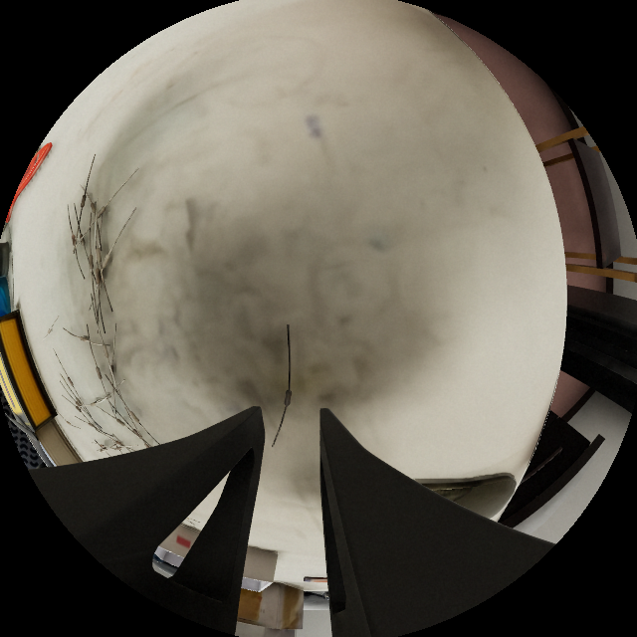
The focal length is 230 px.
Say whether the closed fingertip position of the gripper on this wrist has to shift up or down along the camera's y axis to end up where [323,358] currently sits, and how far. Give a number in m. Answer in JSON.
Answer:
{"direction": "up", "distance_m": 0.021}

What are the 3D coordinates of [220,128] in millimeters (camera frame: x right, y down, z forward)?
(-37, -72, 59)

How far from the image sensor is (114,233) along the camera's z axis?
0.066 m

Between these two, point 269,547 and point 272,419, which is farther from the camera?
point 269,547

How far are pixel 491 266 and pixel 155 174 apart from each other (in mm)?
142

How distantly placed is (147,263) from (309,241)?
0.213ft

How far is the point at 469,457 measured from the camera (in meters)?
0.096

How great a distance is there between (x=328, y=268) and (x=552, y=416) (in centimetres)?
82.8

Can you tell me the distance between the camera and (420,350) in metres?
0.079

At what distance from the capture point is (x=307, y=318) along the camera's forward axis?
76mm

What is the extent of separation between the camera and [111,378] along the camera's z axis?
7.9 cm

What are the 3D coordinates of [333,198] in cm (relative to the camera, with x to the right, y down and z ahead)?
(0.5, -3.9, 6.7)

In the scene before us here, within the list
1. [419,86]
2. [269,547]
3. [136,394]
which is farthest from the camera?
[269,547]

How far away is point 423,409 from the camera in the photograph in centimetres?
8.5

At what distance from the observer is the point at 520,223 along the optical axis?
6.7 centimetres

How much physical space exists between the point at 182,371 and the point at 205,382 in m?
0.011

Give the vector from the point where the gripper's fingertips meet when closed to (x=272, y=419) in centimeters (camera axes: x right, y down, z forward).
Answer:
(-1.0, 0.6, 1.4)

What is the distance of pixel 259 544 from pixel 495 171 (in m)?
0.297

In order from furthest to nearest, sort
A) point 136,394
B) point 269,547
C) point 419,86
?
point 269,547 > point 136,394 > point 419,86

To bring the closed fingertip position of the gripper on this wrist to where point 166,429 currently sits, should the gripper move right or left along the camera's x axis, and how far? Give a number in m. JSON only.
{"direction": "left", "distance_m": 0.069}

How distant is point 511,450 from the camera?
3.87 inches

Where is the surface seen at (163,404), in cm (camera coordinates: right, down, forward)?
(-7.4, 4.1, 8.5)

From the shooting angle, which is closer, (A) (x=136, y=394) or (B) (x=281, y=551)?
(A) (x=136, y=394)

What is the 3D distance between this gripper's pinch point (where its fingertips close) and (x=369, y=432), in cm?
3.8

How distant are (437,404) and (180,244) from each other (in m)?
0.123

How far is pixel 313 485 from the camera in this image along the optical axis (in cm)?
9.6
